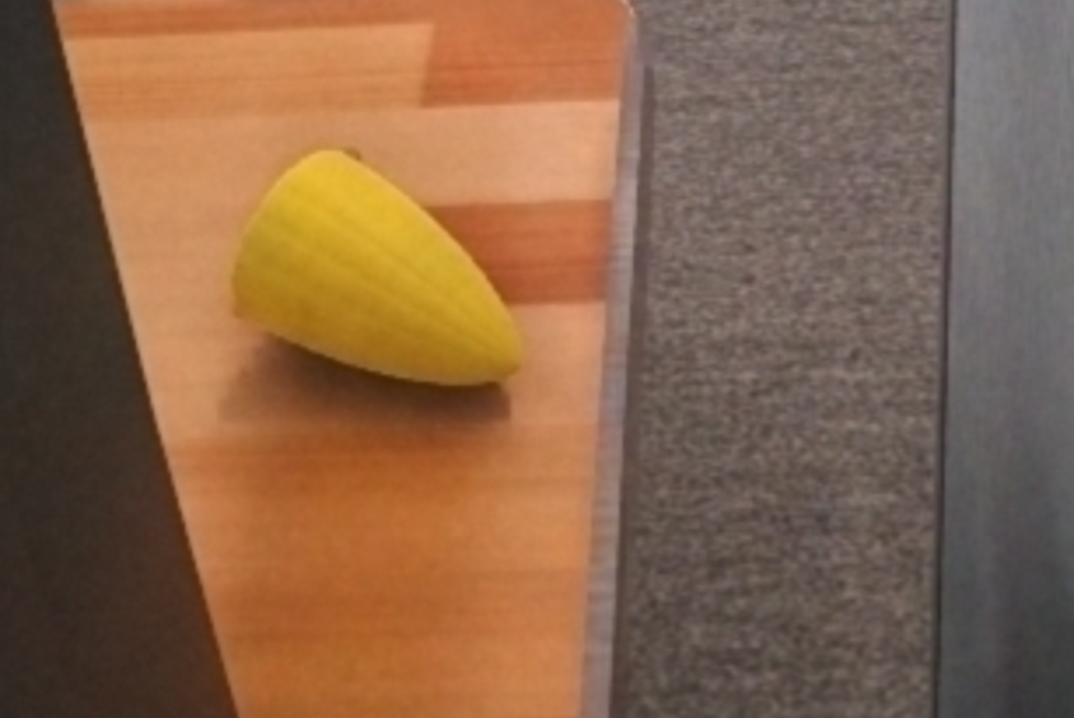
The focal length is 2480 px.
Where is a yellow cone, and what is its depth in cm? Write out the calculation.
Location: (351, 264)
Opposite edges: (258, 210), (509, 377)
Size in pixels = √((509 − 258)² + (377 − 210)²) = 301 px
Physical size ≈ 4.7 cm
Distance = focal length × physical size / size in pixels = 2480 × 4.7 / 301 = 38.7 cm
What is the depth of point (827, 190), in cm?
130.6
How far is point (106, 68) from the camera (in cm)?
48.1
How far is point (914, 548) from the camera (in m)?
1.089
